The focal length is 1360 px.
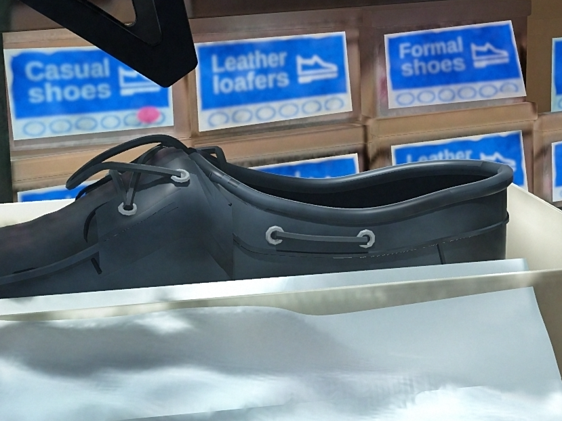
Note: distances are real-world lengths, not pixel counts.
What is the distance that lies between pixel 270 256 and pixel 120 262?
0.06 m

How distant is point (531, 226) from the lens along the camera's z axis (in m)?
0.56

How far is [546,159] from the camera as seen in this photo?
3.894 ft

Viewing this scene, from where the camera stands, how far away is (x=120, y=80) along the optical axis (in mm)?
995

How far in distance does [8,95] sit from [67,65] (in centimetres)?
4.8

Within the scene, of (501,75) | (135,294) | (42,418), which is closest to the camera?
(42,418)

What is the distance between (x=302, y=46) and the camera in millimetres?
1070

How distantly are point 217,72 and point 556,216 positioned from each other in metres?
0.54

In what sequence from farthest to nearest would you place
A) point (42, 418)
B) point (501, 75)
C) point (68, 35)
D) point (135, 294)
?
point (501, 75)
point (68, 35)
point (135, 294)
point (42, 418)

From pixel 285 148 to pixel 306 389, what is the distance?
0.67m

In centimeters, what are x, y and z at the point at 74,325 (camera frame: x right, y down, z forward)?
(-6.4, 3.6, 42.4)

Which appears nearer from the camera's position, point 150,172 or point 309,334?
point 309,334

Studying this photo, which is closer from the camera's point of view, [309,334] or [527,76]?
[309,334]

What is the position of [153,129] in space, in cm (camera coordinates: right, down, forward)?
(-9.5, -6.1, 101.6)

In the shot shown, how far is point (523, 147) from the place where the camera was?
1.17 m

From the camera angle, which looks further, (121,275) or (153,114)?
(153,114)

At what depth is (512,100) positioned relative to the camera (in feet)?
3.84

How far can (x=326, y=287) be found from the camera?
445 millimetres

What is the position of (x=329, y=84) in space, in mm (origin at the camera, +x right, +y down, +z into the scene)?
(39, -100, 1087)

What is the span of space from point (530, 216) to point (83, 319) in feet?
0.71

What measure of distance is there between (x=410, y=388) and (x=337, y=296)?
0.127 ft

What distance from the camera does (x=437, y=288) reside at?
0.45 m

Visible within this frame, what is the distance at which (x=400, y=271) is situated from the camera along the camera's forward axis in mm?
451
